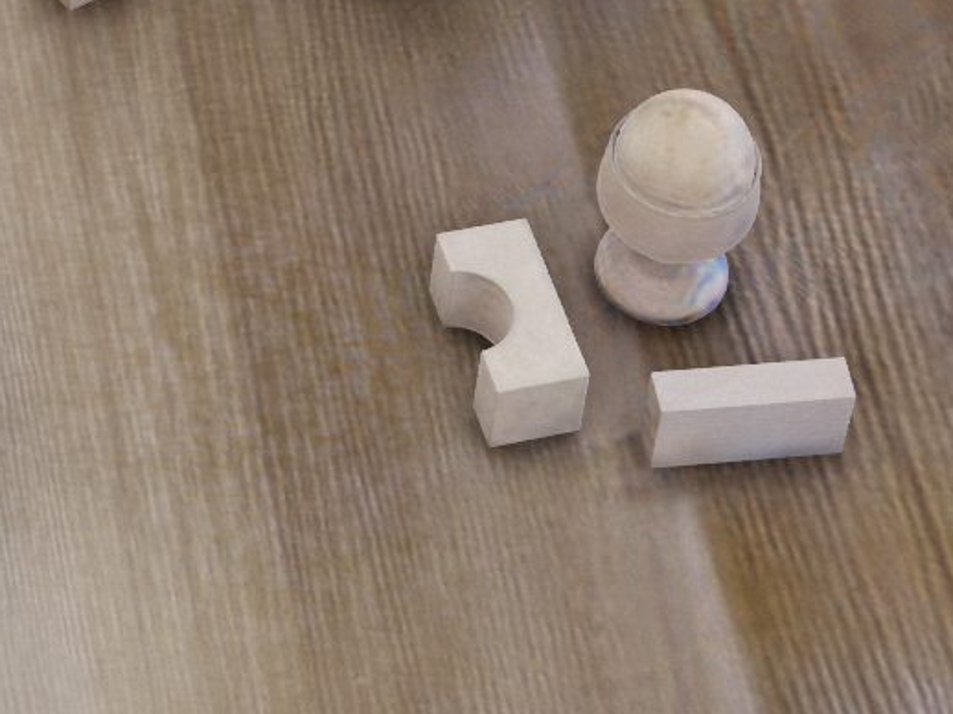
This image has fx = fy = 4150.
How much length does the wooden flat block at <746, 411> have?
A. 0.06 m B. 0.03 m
A.
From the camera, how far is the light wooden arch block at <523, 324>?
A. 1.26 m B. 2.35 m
A.
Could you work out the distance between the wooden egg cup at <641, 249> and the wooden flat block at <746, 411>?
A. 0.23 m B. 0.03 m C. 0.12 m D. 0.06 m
D.
